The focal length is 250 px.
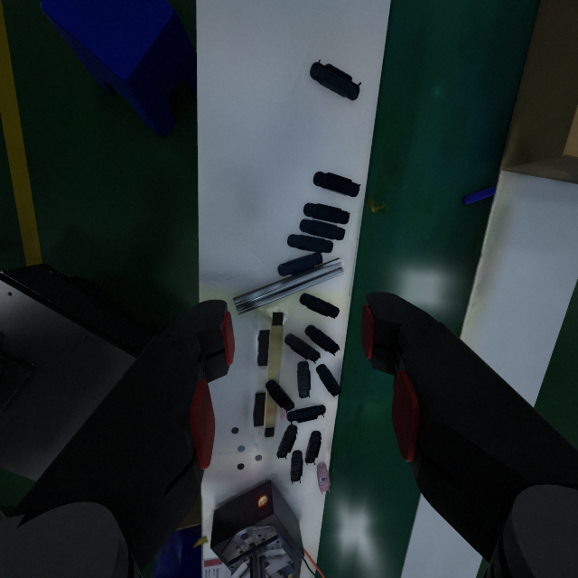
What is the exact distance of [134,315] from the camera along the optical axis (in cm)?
111.3

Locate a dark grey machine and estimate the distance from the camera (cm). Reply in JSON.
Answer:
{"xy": [252, 516], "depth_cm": 54.2}

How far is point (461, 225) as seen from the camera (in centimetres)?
53.9

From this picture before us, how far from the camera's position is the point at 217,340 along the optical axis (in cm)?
16.2

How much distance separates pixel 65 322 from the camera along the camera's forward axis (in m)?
0.683

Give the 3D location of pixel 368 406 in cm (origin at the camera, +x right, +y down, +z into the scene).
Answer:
(19.2, 28.6, 61.3)

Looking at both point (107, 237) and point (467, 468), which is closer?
point (467, 468)

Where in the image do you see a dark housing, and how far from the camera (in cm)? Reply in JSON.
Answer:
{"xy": [306, 386], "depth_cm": 56.0}

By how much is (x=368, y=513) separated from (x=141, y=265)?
117.3 cm

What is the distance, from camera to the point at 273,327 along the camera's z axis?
0.517m

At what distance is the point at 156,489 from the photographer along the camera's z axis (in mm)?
84

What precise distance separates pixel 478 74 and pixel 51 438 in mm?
1386

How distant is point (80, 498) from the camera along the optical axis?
6.8 centimetres

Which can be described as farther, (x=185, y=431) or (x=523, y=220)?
(x=523, y=220)

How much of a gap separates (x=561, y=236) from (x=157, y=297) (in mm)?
1329

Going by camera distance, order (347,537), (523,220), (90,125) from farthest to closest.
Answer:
(90,125)
(347,537)
(523,220)

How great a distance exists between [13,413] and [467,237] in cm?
127.0

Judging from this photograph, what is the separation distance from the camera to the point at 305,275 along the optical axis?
0.473 metres

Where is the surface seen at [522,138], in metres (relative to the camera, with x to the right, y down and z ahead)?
(0.441, -0.284, 0.477)
